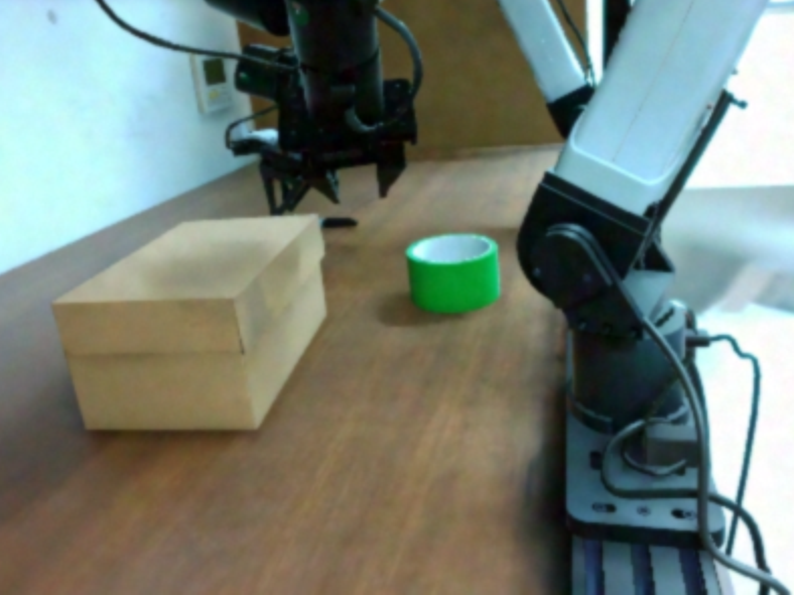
Is the brown cardboard box or is the green tape roll the farther one from the camera?
The green tape roll.
Is the width of the green tape roll above 20 centimeters?
No.
Give me the width of the brown cardboard box, please.
21.7 centimeters.
